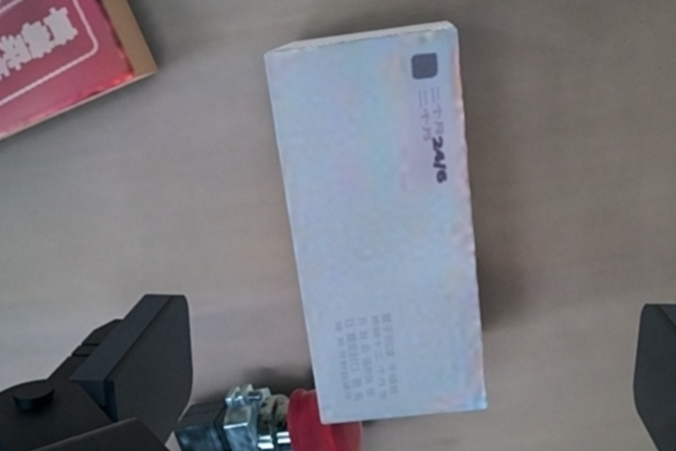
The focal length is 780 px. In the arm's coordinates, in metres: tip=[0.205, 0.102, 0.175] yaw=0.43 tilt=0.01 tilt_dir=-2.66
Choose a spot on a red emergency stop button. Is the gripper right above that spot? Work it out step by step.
Red emergency stop button: at (215, 437)
Going straight down, the gripper lands at: (414, 208)
Gap right in the picture: about -0.078 m
Gap up in the picture: about -0.106 m
Picture right, in the arm's axes = (cos(yaw), sin(yaw)) = (cos(0.43), sin(0.43)) = (0.909, 0.417)
Picture up, in the arm's axes = (-sin(yaw), cos(yaw)) = (-0.417, 0.909)
Move = gap right * picture right + gap up * picture up = -0.078 * (0.909, 0.417) + (-0.106) * (-0.417, 0.909) = (-0.027, -0.129) m
New position = tip + move = (0.205, 0.102) + (-0.027, -0.129) = (0.178, -0.027) m
Distance to move = sqrt((-0.027)^2 + (-0.129)^2) = 0.132 m
Lined up (within 0.02 m)? 0.132 >= 0.02, so no
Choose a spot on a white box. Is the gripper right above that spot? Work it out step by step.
White box: at (361, 251)
Going straight down, the gripper lands at: (414, 208)
Gap right in the picture: about -0.017 m
Gap up in the picture: about -0.014 m
Picture right, in the arm's axes = (cos(yaw), sin(yaw)) = (cos(0.43), sin(0.43)) = (0.909, 0.417)
Picture up, in the arm's axes = (-sin(yaw), cos(yaw)) = (-0.417, 0.909)
Move = gap right * picture right + gap up * picture up = -0.017 * (0.909, 0.417) + (-0.014) * (-0.417, 0.909) = (-0.010, -0.020) m
New position = tip + move = (0.205, 0.102) + (-0.010, -0.020) = (0.195, 0.082) m
Distance to move = sqrt((-0.010)^2 + (-0.020)^2) = 0.022 m
Lined up (within 0.02 m)? 0.022 >= 0.02, so no
